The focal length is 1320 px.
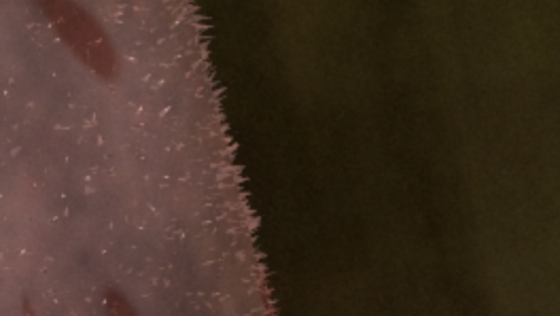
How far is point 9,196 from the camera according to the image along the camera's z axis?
146mm

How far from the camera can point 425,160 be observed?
0.904 ft

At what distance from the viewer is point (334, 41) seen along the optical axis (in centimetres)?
27.5

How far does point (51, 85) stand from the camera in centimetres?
14.7

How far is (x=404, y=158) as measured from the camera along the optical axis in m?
0.275

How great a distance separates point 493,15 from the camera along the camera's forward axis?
0.279 m

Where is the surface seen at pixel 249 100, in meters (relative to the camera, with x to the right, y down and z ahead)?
(-0.006, -0.012, 0.273)

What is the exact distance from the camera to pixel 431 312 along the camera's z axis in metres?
0.274

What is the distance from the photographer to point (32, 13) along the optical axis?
0.480ft

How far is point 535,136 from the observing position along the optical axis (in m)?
0.278
